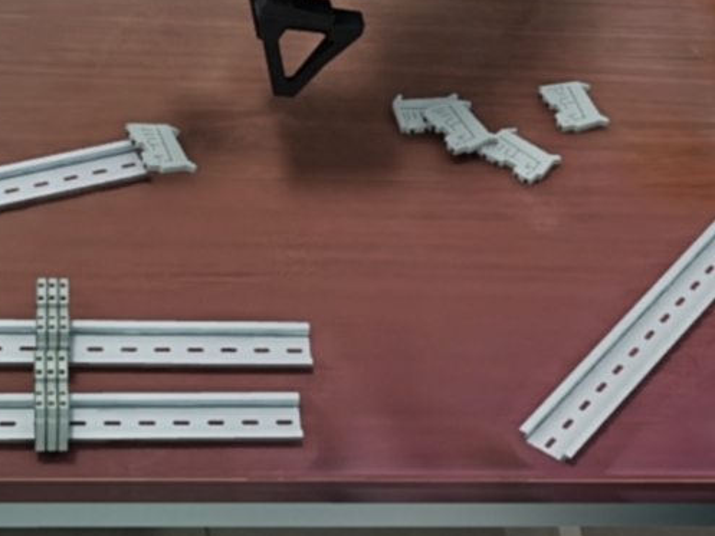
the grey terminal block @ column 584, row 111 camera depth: 155 cm
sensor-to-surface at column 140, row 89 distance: 153 cm
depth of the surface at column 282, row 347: 136 cm
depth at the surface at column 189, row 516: 132 cm
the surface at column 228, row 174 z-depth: 147 cm
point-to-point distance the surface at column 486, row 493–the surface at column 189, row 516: 17 cm
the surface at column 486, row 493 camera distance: 130 cm
